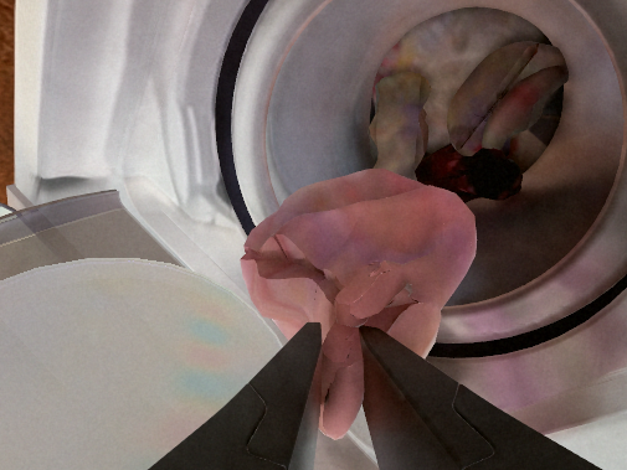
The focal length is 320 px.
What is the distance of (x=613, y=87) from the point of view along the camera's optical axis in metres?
0.168

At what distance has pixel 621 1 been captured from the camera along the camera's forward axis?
0.355ft

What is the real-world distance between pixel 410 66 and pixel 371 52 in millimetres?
57

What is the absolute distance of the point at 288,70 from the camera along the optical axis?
0.709ft

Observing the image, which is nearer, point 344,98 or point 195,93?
point 195,93

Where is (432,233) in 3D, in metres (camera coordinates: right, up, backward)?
(0.042, 0.000, -0.112)

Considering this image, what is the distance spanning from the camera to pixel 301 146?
27.5 cm

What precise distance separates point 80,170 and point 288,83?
141 mm

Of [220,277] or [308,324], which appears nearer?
[308,324]

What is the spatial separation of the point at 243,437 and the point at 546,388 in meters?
0.156

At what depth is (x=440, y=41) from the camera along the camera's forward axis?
316 mm

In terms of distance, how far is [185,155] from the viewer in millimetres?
187

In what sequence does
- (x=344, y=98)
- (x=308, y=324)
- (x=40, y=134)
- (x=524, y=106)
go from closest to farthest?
1. (x=308, y=324)
2. (x=40, y=134)
3. (x=524, y=106)
4. (x=344, y=98)

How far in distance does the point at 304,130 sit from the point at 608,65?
19.4 centimetres

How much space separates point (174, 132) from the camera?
0.178 meters

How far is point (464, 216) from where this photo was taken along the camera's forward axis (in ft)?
0.377

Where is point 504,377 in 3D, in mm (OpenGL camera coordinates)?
(93, -70, -157)
